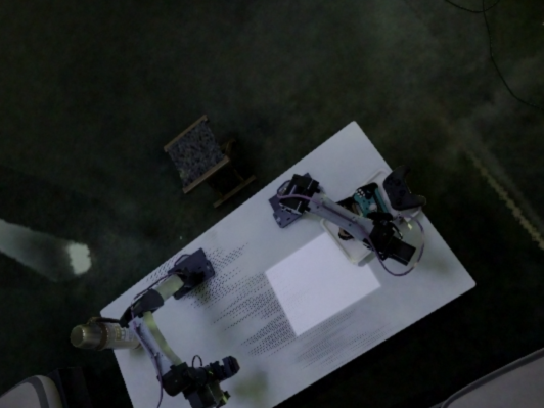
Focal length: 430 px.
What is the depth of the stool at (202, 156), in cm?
210.3
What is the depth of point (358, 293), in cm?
140.4
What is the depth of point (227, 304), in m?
1.590
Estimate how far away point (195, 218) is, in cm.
230.9
